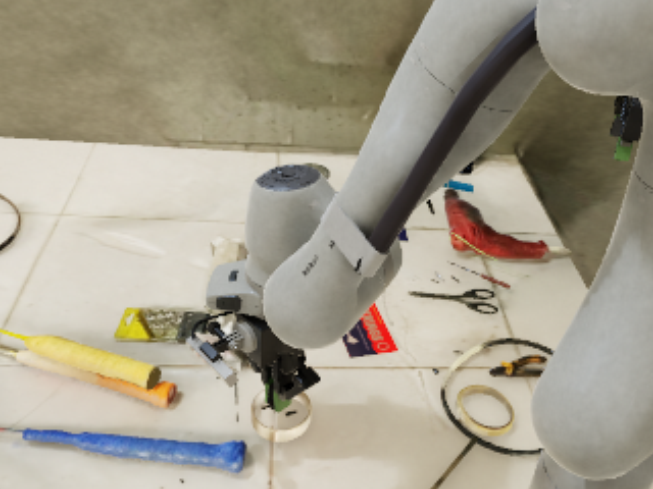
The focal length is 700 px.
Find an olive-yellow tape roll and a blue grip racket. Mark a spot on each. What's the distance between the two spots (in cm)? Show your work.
Olive-yellow tape roll: at (503, 400), depth ≈ 105.5 cm
Blue grip racket: at (127, 449), depth ≈ 88.2 cm
Difference in the image plane ≈ 49.8 cm
Depth difference = 105.5 − 88.2 = 17.3 cm
Total distance = √(difference in the image plane² + depth difference²) = √(49.8² + 17.3²) = 52.7 cm
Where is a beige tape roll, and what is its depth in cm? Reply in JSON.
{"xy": [305, 398], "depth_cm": 99.5}
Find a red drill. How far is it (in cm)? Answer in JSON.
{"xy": [462, 214], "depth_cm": 139.0}
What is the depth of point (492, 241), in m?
1.361
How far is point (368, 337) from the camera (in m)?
1.140
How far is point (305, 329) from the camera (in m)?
0.671
